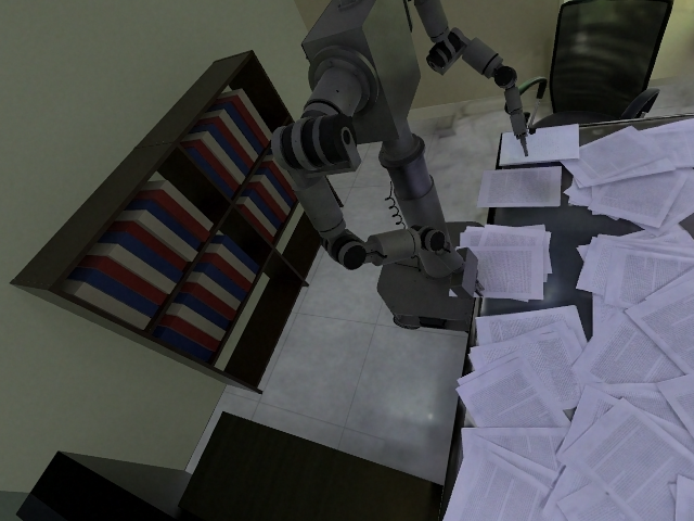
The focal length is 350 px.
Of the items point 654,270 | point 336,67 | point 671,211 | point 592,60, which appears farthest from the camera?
point 592,60

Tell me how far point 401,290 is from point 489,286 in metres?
0.62

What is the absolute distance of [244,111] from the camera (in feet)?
6.47

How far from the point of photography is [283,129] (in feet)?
2.44

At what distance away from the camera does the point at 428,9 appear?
117.4 cm

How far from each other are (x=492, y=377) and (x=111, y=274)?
146.2 centimetres

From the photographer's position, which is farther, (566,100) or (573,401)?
(566,100)

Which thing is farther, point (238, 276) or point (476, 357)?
point (238, 276)

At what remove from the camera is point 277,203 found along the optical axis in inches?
88.36

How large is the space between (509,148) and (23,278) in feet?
6.53

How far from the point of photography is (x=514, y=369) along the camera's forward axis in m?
0.99

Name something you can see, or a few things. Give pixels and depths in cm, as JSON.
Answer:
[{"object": "scattered white printed sheets", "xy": [524, 471], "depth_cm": 84.5}, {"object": "white printed sheet", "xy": [544, 191], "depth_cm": 129.5}]

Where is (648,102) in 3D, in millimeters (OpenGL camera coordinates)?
(1366, 712, -1494)

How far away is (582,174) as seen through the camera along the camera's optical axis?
1.27 m

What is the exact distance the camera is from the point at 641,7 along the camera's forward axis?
4.572 feet

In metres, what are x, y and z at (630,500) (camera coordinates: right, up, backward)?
(0.632, -0.534, -0.738)

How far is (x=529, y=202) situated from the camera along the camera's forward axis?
4.246 ft

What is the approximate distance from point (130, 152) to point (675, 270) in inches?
86.98
